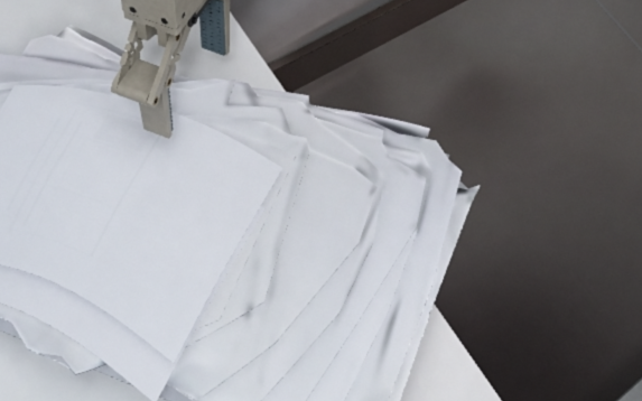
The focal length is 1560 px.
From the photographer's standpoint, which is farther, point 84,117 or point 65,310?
point 84,117

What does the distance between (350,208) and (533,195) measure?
2.899 ft

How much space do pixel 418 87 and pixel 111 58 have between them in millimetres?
888

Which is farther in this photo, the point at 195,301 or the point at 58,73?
the point at 58,73

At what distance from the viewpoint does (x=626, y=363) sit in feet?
6.068

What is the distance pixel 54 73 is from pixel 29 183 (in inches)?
4.13

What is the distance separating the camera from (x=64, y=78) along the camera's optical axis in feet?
3.814

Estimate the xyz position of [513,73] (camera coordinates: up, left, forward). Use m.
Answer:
(0.164, -0.248, 2.023)

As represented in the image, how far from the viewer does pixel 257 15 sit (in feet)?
5.978

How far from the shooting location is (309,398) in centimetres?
104.5

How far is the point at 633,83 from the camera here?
201.8 cm

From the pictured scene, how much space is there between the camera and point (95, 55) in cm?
117.1

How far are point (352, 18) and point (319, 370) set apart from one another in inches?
38.28

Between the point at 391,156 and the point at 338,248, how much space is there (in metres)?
0.084

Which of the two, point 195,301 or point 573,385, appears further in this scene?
point 573,385

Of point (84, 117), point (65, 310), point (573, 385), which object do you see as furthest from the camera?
point (573, 385)

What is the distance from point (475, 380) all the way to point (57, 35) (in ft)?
1.349

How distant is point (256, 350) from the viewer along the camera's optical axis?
3.434ft

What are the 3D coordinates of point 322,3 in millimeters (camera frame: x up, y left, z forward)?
(238, -1, 1887)

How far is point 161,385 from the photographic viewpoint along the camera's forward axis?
102.0cm

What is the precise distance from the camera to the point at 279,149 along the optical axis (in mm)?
1109

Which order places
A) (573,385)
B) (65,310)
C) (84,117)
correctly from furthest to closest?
1. (573,385)
2. (84,117)
3. (65,310)

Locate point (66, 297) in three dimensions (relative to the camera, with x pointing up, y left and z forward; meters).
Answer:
(-0.066, 0.172, 1.051)
